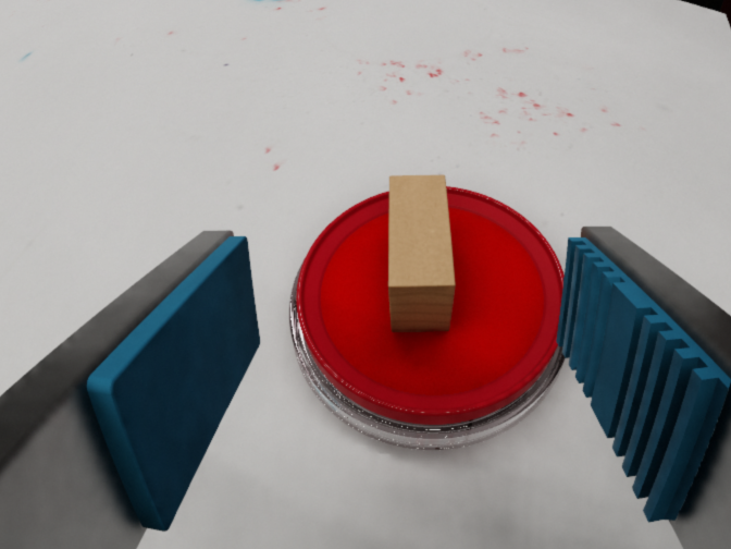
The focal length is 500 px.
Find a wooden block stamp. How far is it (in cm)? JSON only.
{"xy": [424, 280], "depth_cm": 10.9}
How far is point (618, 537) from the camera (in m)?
0.099
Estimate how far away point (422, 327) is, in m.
0.122
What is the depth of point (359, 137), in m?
0.200
